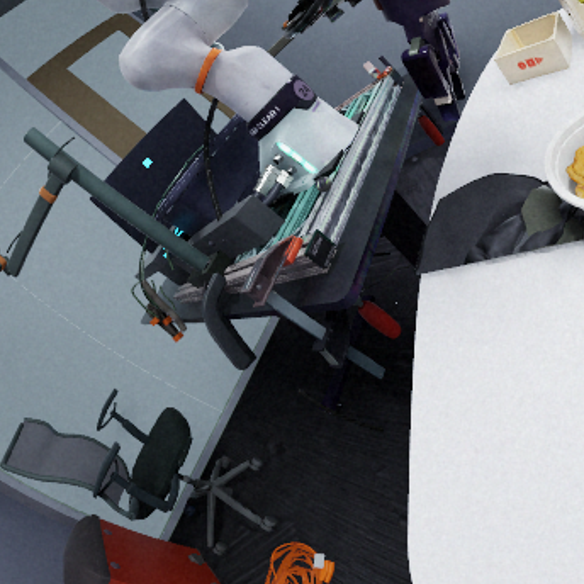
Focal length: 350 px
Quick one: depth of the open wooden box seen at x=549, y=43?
Roughly 13.1 inches.

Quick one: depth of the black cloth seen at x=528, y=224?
Roughly 12.0 inches.

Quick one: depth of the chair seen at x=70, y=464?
Roughly 46.7 inches.

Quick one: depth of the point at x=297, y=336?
Roughly 80.5 inches.

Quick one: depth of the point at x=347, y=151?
Roughly 19.9 inches.

